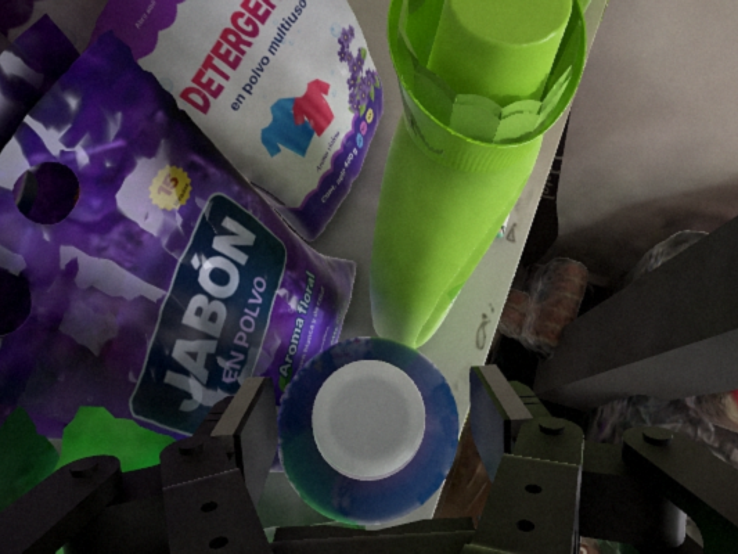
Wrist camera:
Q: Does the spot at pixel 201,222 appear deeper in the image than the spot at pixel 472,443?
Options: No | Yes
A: No
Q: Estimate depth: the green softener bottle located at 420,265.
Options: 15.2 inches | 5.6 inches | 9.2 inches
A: 9.2 inches
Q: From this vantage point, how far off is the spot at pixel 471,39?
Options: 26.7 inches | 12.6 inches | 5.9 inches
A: 5.9 inches
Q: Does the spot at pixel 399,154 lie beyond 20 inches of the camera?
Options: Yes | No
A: No
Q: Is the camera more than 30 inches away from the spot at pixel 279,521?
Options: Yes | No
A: No
